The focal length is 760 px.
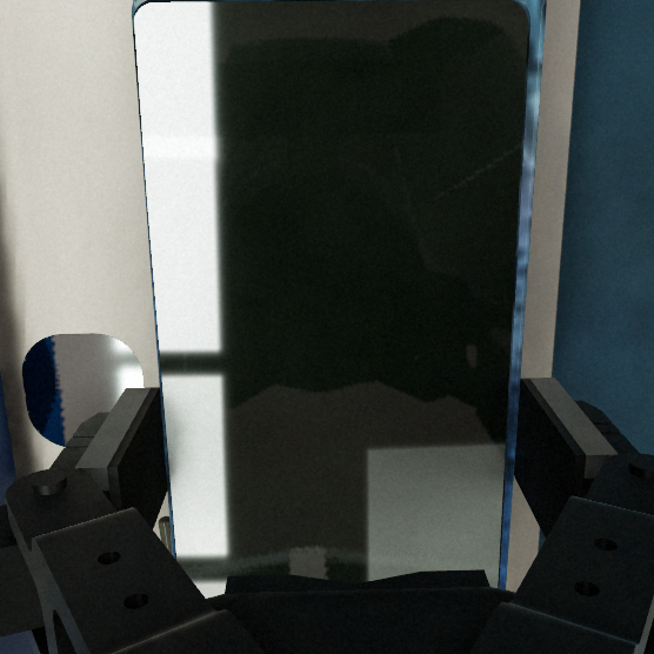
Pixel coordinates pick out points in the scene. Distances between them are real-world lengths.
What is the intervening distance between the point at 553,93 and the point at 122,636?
0.459ft

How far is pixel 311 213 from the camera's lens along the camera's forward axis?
0.139 m

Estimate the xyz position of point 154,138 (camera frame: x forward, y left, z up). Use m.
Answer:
(0.134, 0.030, 0.033)

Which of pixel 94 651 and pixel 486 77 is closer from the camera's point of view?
pixel 94 651

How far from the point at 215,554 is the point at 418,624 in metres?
0.087

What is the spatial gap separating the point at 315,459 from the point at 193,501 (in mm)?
27

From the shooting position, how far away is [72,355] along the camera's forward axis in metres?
0.176

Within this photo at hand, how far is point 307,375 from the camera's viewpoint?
14.8cm

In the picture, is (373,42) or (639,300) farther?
(639,300)

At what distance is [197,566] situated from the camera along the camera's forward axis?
0.524 ft

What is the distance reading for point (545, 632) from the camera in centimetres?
6.6

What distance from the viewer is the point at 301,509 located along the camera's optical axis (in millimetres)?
156

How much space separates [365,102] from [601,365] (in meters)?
0.099

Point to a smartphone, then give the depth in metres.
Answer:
(369,429), 0.152 metres

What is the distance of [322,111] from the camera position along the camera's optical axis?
13.4cm

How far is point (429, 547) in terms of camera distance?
160 mm

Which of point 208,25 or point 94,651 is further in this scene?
point 208,25

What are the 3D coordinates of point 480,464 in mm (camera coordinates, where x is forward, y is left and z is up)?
(155, -31, -28)
